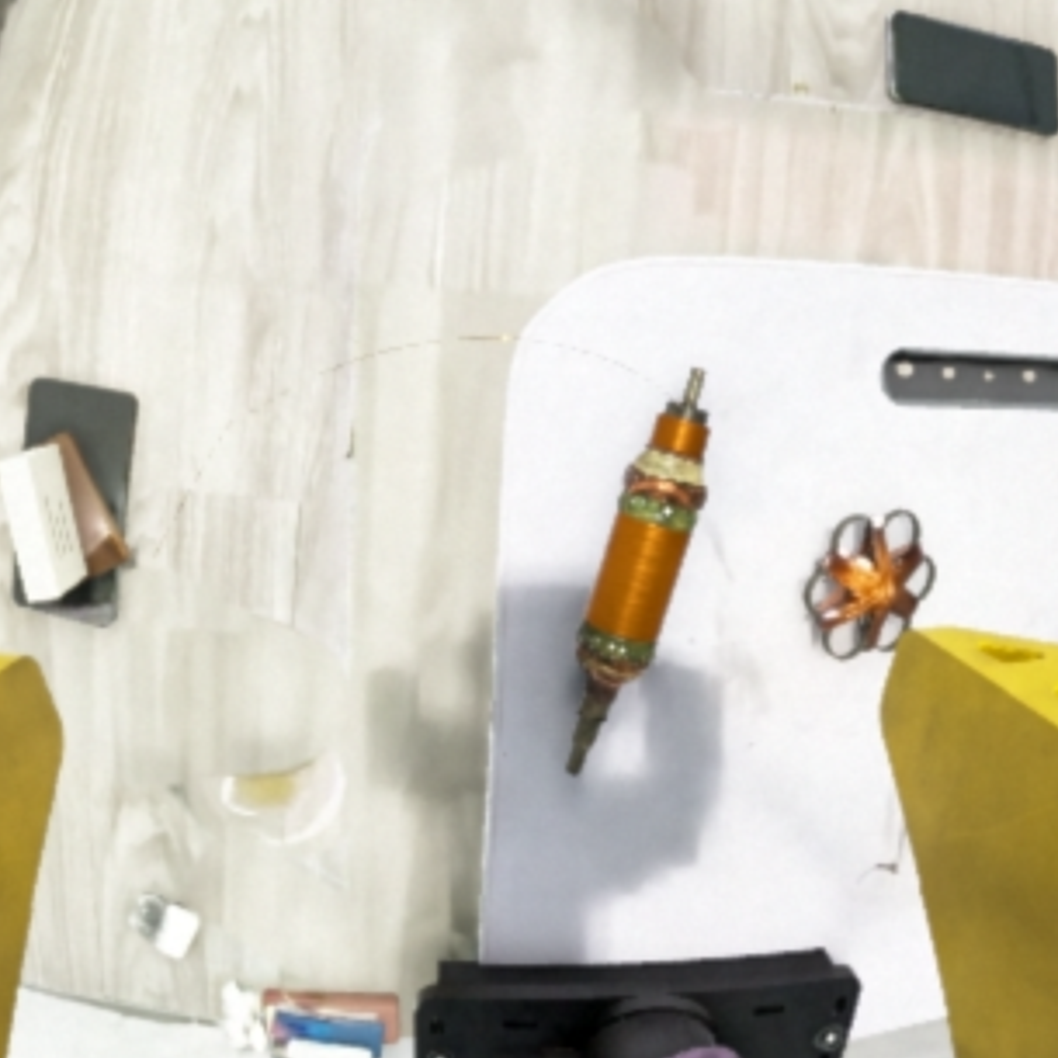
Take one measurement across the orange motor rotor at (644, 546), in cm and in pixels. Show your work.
True size ≈ 16.1 cm
Opposite edges: (569, 772), (704, 369)
Size in pixels = √((704 - 569)² + (772 - 369)²) = 425 px
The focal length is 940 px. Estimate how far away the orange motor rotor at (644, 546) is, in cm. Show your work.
Depth = focal length · true size / size in pixels = 940 · 16.1 / 425 = 35.6 cm
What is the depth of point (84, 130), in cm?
58.3
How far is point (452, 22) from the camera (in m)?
0.578
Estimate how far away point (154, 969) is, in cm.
63.5
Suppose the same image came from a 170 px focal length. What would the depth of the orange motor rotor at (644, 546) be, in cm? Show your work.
Depth = focal length · true size / size in pixels = 170 · 16.1 / 425 = 6.4 cm
